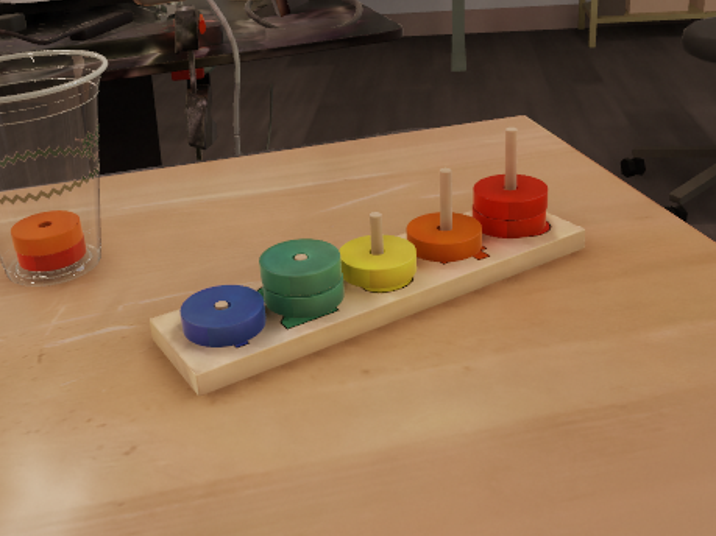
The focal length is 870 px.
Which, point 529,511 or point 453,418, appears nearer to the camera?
point 529,511

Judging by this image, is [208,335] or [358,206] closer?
[208,335]

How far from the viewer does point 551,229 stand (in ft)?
1.474

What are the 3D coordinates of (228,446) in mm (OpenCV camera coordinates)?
(-48, 66, 328)

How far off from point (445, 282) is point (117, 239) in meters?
0.199

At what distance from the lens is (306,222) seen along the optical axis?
0.501m

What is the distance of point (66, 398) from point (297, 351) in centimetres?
9.8

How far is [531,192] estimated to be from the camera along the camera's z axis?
44.0 cm

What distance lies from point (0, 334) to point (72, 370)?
0.056 m

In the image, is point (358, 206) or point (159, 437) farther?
point (358, 206)

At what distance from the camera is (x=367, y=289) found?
15.93 inches

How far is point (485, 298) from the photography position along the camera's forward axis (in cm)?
41.5

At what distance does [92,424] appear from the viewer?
34.3cm

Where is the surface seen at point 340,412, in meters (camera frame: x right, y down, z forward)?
(-0.007, 0.056, 0.344)

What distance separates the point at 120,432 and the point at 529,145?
1.169 ft

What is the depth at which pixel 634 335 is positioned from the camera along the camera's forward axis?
1.253 ft

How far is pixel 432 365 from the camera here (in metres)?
0.369
